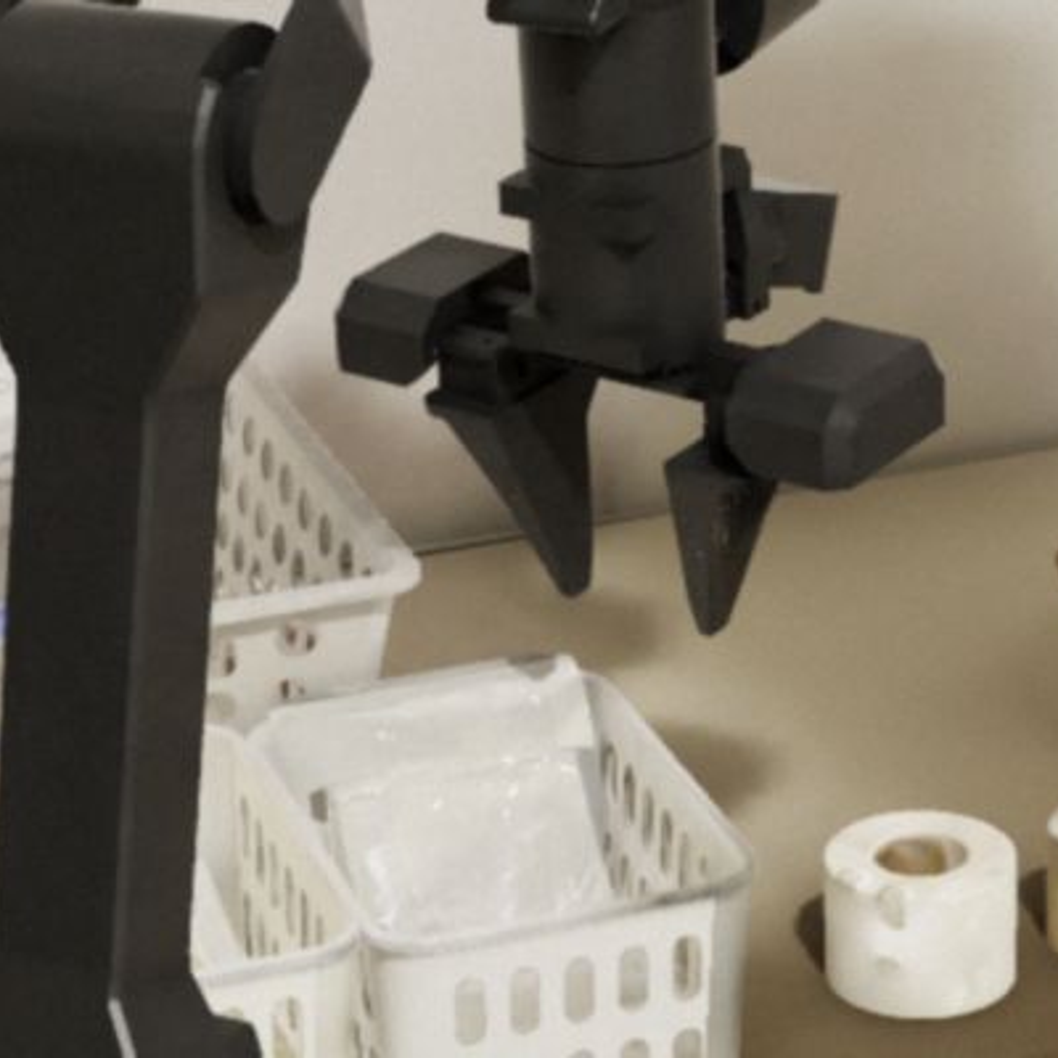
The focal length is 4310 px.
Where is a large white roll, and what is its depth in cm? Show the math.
Pixel: (887, 911)
Endpoints: (825, 915), (1015, 915)
Apparent size = 1015 − 825 = 190 px
Actual size ≈ 5.9 cm
Depth = focal length × actual size ÷ apparent size = 4310 × 5.9 ÷ 190 = 133.8 cm
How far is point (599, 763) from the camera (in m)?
1.39
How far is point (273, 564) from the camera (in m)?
1.50
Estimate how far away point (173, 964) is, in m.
1.05
